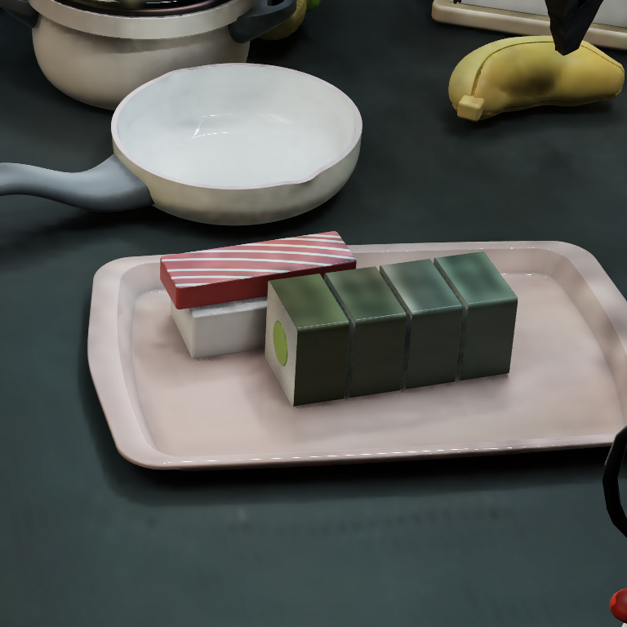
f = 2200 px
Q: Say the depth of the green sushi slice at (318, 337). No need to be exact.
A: 0.85 meters.
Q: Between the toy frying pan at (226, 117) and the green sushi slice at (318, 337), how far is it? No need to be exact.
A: 0.23 meters.
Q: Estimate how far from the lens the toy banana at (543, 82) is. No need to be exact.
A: 1.08 meters.
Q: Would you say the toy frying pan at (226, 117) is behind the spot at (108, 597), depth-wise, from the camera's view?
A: Yes.
